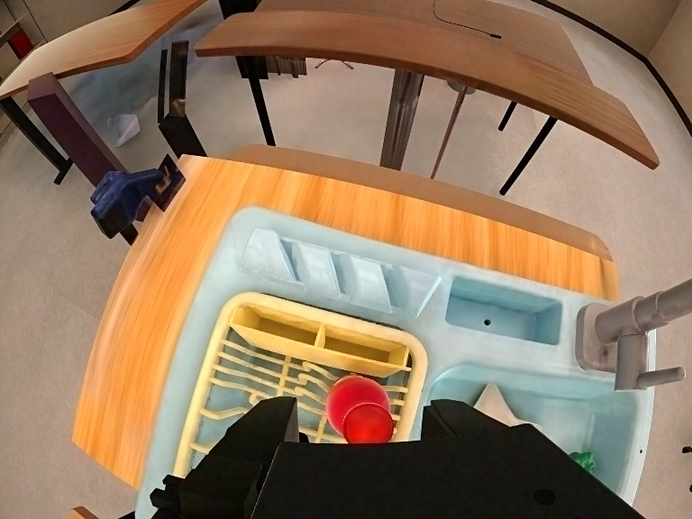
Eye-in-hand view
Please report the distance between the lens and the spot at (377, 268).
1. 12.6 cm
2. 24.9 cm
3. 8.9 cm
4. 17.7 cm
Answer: 4
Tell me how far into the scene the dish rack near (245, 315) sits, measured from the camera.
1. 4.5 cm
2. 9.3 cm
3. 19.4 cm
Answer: 3
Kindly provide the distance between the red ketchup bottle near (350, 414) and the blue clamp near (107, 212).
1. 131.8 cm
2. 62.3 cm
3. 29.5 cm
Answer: 3
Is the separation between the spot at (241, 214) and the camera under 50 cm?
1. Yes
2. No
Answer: 1
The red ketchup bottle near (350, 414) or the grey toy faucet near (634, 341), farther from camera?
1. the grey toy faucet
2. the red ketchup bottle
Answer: 1
